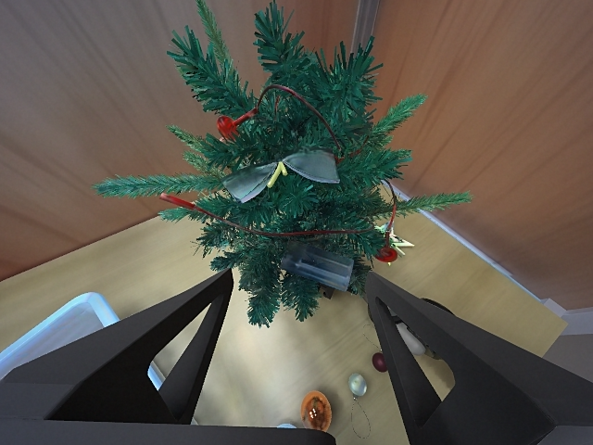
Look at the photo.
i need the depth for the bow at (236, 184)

approx. 0.136 m

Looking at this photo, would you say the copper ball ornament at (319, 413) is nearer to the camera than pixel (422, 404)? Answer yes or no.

no

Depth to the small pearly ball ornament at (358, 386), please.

approx. 0.283 m

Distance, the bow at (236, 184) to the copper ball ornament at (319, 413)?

approx. 0.332 m

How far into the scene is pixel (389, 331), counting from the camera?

approx. 0.090 m

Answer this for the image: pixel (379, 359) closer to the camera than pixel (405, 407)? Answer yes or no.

no

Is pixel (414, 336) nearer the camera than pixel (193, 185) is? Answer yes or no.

no

